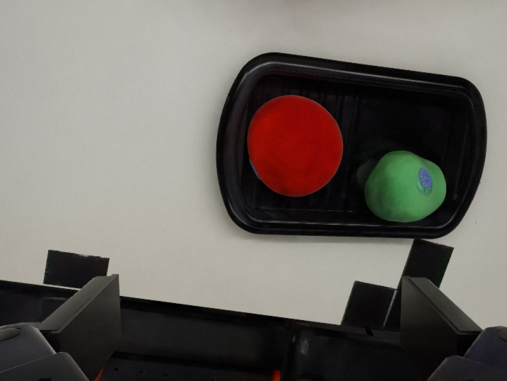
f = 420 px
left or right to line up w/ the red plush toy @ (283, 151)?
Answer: Right
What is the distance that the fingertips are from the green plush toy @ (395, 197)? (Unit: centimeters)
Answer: Around 24 cm
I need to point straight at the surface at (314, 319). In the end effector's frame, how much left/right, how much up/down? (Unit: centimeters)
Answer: Right: 5 cm, down: 13 cm
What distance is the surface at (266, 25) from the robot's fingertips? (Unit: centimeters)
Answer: Around 28 cm
